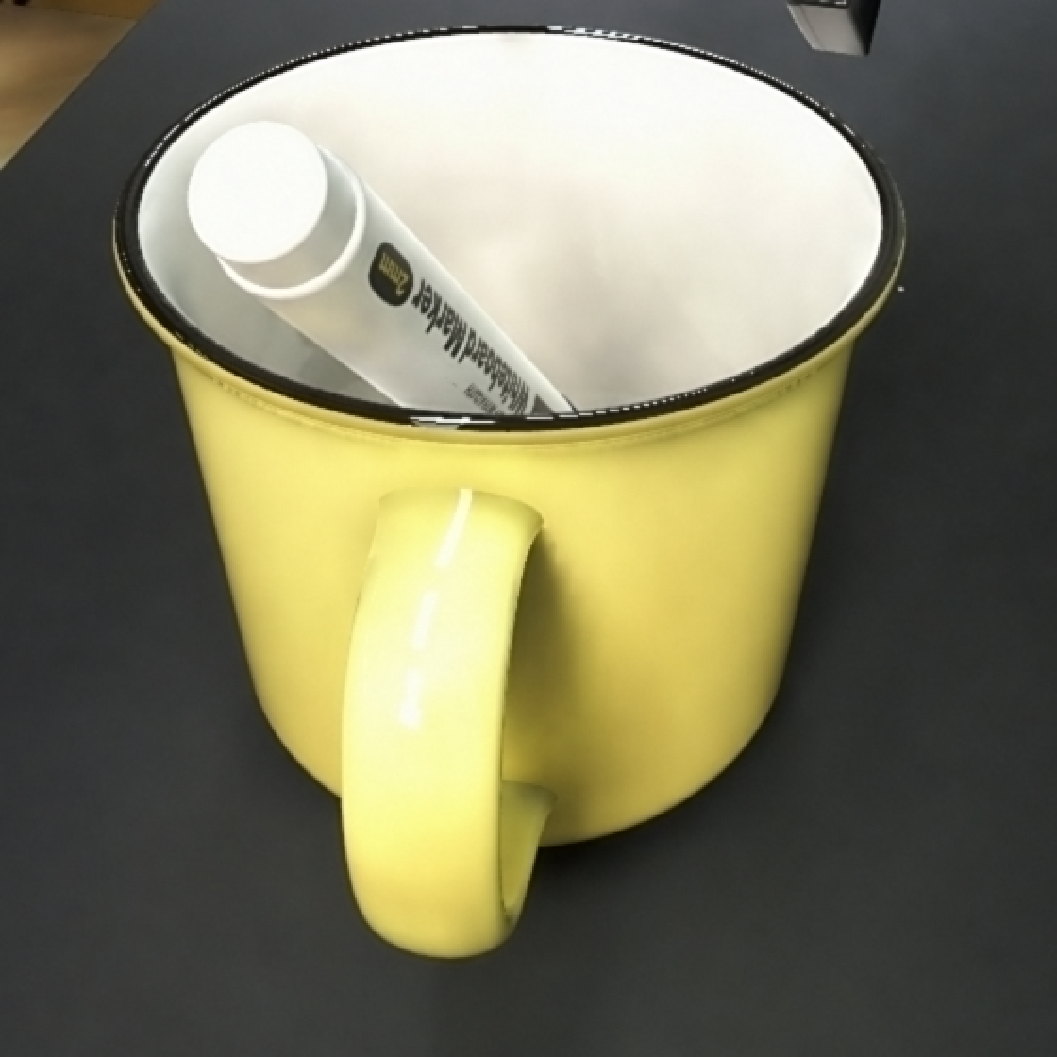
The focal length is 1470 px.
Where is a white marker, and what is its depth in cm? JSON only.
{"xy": [421, 336], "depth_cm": 14.9}
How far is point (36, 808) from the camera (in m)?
0.216
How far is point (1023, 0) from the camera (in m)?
0.443
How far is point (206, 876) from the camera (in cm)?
20.8
